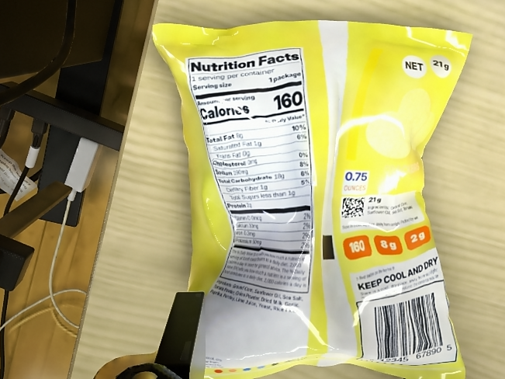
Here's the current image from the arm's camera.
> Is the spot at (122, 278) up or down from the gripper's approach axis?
down
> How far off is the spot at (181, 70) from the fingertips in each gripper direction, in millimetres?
left 57 mm, up 60 mm, forward 83 mm
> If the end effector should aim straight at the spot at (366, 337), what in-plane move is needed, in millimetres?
right 14 mm, down 42 mm
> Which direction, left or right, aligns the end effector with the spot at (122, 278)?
left
